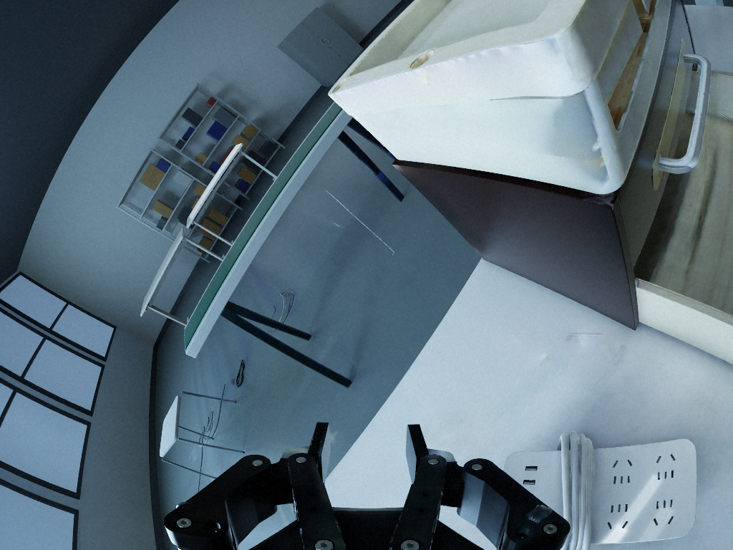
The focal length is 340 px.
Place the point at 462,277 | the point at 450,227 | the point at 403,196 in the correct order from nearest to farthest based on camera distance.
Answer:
1. the point at 462,277
2. the point at 450,227
3. the point at 403,196

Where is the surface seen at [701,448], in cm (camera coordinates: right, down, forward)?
(30.5, 15.8, 17.1)

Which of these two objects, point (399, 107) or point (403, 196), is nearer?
point (399, 107)

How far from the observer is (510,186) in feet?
0.733

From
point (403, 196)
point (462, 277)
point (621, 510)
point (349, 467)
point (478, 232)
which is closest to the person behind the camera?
point (621, 510)

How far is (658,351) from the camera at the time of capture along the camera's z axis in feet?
0.816

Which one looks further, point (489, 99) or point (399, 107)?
point (399, 107)

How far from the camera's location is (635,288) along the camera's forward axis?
0.226 meters

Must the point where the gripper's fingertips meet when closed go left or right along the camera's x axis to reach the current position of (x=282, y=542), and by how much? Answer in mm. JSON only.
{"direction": "left", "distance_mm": 27}

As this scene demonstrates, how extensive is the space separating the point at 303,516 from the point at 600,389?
1.066ft

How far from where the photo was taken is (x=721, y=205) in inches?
8.89

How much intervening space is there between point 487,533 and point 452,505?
0.072 feet

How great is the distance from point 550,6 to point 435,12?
24.4 cm

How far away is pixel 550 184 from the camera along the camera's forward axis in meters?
0.194

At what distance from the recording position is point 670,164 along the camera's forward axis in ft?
0.594

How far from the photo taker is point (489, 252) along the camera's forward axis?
418 mm

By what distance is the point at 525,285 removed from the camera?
1.334 feet

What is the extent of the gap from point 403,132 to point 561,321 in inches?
10.73

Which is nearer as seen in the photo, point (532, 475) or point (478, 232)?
point (532, 475)

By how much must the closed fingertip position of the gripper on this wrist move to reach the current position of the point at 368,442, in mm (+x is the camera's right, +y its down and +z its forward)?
(2, 154, 281)

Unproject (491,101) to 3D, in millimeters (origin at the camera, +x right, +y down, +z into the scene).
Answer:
(68, -94, 160)

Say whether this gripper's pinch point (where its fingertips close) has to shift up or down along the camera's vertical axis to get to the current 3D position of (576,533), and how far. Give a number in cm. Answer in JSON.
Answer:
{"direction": "down", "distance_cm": 11.3}

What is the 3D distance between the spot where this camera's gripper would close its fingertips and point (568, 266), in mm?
232

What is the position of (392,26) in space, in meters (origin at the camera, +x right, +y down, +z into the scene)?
(0.027, -0.252, 0.283)

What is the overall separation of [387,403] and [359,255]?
65.43 inches

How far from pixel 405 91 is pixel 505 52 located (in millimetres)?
92

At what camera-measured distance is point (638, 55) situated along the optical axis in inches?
5.99
